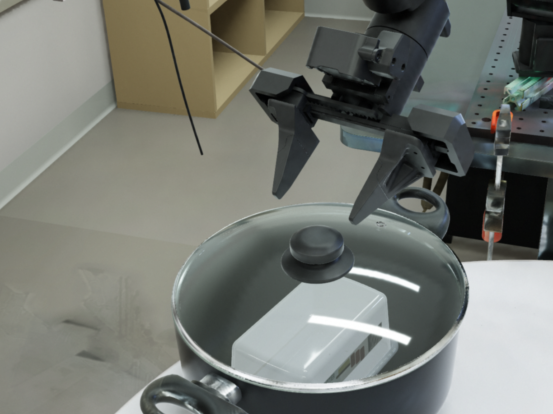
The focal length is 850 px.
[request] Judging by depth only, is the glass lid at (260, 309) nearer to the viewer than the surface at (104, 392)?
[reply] yes
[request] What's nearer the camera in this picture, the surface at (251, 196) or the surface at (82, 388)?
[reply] The surface at (82, 388), by the look of it.
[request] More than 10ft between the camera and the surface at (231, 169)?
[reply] no
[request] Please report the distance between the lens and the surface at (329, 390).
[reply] 2ft or so.
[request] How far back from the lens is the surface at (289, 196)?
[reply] Its depth is about 8ft.
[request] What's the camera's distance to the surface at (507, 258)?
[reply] Approximately 7ft.
